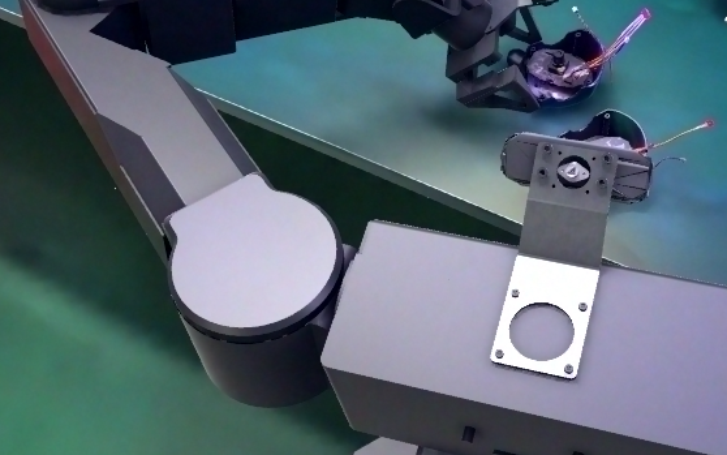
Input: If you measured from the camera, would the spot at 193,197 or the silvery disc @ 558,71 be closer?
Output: spot at 193,197
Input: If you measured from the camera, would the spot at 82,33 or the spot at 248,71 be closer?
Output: spot at 82,33
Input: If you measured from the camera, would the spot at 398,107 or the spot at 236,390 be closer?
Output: spot at 236,390
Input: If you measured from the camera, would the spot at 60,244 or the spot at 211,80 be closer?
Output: spot at 211,80
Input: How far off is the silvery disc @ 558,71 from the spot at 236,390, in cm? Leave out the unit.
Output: 53.9
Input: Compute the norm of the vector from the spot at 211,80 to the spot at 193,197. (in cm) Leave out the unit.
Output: 47.5
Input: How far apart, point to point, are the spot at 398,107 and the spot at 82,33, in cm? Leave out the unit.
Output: 38.4
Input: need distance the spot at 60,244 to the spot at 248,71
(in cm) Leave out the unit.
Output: 98.4
